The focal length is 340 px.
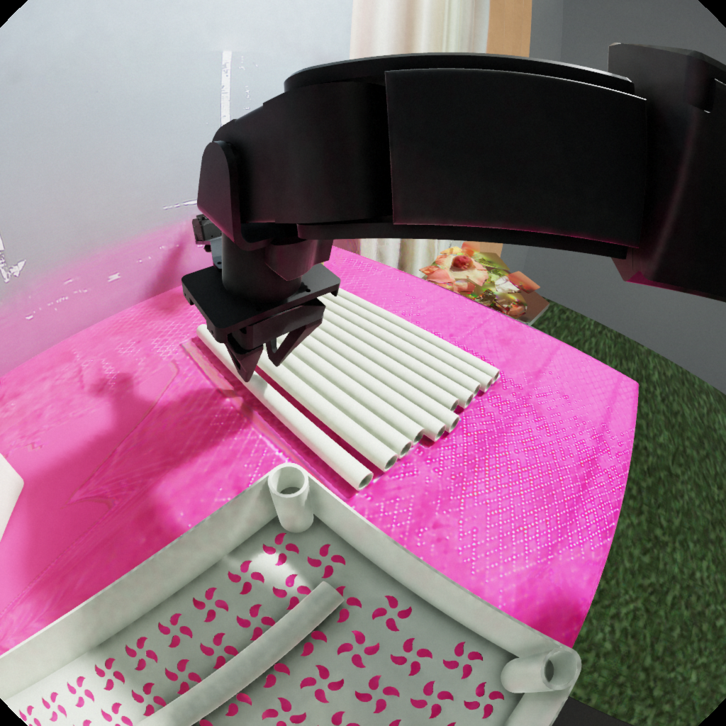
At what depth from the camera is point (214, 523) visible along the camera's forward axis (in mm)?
169

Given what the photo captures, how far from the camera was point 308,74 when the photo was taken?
0.100 m

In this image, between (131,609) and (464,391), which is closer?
(131,609)

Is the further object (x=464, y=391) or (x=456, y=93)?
(x=464, y=391)

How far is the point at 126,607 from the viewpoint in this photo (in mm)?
131

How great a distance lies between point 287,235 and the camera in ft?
0.590

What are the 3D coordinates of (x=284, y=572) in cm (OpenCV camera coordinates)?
(-5.1, 13.5, 18.8)

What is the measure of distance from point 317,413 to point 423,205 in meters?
0.214

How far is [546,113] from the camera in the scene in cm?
8.3

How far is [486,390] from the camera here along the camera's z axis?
342 mm

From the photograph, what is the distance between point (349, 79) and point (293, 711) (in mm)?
304

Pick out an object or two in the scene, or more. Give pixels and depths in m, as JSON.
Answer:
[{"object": "white plastic tube", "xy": [349, 472], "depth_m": 0.241}, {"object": "white perforated tray", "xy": [395, 571], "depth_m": 0.181}]

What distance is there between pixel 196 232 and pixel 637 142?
0.304 meters

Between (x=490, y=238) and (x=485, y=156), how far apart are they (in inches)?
1.29

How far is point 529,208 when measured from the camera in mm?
103

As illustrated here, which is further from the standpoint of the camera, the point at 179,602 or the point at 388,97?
the point at 179,602

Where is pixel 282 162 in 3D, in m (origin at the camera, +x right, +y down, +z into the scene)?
(-0.033, -0.083, 0.121)

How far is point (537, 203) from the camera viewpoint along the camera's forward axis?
101 mm
